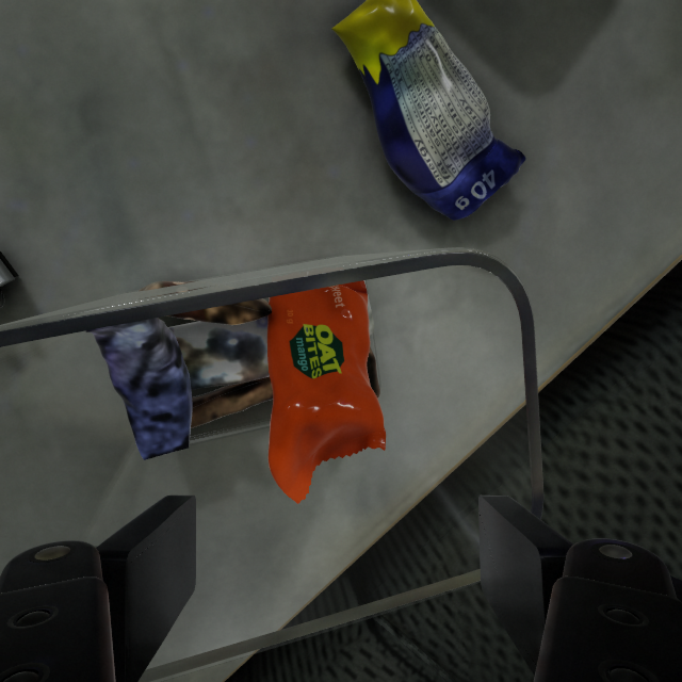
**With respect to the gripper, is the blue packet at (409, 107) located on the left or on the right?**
Right, as far as I can tell.

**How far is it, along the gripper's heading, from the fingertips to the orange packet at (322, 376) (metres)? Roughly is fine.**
0.09 metres more.

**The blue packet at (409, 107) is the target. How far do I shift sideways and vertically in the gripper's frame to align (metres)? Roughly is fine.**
The alignment correction needed for the blue packet at (409, 107) in the end effector's frame is 0.03 metres to the right and 0.16 metres up.

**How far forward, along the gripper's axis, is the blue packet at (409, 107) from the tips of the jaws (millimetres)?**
Around 109 millimetres to go.

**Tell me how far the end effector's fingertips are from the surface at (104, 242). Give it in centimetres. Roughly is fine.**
Approximately 20 centimetres.

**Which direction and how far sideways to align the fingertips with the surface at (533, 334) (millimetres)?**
Should be 55 millimetres to the right.

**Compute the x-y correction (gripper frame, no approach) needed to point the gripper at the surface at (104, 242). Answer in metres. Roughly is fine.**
The sideways and vertical offset from the gripper's axis to the surface at (104, 242) is 0.12 metres to the left and 0.10 metres up.

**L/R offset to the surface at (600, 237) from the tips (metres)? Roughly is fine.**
For the surface at (600, 237): 0.16 metres to the right.

